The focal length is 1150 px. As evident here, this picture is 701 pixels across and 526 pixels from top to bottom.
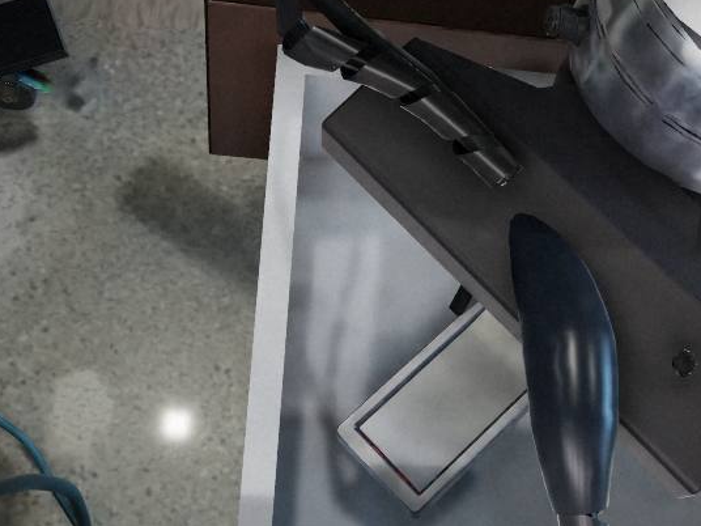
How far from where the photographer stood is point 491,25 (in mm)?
455

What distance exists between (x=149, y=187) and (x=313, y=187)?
2.513ft

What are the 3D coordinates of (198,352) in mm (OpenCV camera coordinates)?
(-161, 95, 1233)

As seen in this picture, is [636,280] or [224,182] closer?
[636,280]

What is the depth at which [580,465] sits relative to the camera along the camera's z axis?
0.261 meters

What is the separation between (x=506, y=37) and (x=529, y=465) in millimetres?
192

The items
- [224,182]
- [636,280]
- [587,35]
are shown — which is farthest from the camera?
[224,182]

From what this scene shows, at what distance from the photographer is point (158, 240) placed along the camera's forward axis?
4.157ft

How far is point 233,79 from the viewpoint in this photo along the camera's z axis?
1.668ft

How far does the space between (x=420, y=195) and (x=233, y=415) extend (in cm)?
94.7

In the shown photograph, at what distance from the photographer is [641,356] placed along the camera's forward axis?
0.925 ft

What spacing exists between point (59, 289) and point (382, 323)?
0.779 meters

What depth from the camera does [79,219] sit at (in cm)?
126.6

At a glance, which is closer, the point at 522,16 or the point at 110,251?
the point at 522,16

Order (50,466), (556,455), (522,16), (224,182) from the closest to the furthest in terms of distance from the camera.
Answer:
1. (556,455)
2. (522,16)
3. (50,466)
4. (224,182)

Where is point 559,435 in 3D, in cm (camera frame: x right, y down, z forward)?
(4.8, 3.9, 26.3)

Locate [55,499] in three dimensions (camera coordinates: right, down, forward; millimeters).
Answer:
(-294, 236, 1174)

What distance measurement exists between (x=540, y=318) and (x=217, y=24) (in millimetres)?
239

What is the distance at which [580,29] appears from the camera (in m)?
0.310

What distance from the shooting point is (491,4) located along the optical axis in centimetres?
45.7

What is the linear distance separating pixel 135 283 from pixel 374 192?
0.969m

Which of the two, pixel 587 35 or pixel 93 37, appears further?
pixel 93 37

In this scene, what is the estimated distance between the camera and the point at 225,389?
1.224m
